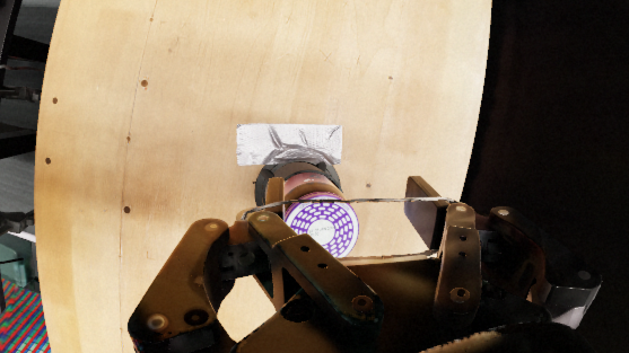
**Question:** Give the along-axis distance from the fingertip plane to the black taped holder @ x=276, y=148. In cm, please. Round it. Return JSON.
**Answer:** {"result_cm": 22}

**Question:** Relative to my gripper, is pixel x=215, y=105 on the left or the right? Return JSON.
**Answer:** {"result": "left"}

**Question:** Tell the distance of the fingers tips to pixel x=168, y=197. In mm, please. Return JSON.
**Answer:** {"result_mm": 278}

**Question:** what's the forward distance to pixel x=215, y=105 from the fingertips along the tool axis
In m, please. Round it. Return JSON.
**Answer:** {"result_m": 0.22}

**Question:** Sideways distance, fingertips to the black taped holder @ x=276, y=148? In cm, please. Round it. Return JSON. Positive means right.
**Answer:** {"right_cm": -4}

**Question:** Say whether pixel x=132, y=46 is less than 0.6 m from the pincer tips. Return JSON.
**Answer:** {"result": true}

